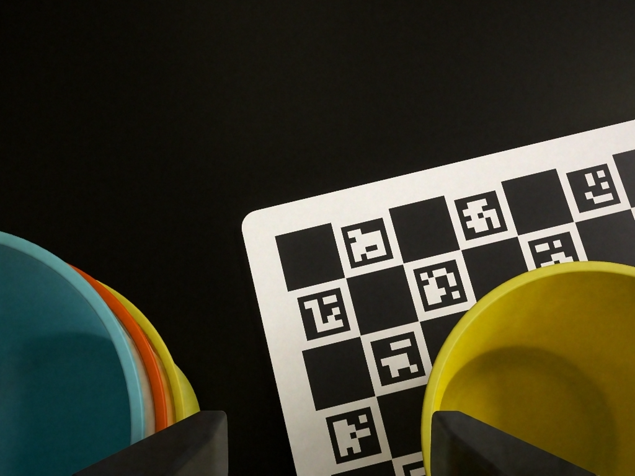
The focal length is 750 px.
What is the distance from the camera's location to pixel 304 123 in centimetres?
27.4

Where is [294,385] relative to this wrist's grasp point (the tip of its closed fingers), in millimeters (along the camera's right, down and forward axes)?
(-9, 16, 128)

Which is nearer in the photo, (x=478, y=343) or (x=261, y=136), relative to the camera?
(x=478, y=343)

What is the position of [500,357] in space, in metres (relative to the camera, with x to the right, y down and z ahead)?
(0.059, 0.038, 0.241)

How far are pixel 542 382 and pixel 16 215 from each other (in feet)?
0.619

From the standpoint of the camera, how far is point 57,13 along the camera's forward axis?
0.940 feet

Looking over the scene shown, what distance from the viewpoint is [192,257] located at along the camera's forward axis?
26.2cm

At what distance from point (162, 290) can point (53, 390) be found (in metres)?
0.059

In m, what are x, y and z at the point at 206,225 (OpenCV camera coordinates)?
(-0.039, -0.004, 0.265)

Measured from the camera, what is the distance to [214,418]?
0.354 feet

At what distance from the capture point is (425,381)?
0.800 ft

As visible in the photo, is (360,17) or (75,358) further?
(360,17)

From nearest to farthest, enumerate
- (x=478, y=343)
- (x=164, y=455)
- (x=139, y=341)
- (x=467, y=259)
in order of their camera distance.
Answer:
(x=164, y=455) → (x=139, y=341) → (x=478, y=343) → (x=467, y=259)

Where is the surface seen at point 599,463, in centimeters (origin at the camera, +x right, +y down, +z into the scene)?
(8.7, 7.0, 23.3)

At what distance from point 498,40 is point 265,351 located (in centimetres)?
14.2

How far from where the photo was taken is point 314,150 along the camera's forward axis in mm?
271

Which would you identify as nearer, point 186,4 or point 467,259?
point 467,259

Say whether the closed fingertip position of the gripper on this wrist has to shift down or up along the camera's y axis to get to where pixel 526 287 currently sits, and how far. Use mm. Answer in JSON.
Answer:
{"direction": "up", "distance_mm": 21}

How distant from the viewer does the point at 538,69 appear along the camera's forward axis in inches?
10.89

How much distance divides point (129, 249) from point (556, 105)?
16.1cm

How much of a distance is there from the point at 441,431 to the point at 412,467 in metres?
0.140

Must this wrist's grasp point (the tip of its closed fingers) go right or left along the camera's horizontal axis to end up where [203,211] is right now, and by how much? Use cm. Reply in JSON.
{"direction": "left", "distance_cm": 4.2}

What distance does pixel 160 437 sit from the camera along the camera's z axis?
0.098 m

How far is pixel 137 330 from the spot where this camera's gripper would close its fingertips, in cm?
5.7

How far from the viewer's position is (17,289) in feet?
0.554

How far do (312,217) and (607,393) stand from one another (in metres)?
0.109

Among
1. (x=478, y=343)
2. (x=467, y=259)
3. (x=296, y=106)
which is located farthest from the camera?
(x=296, y=106)
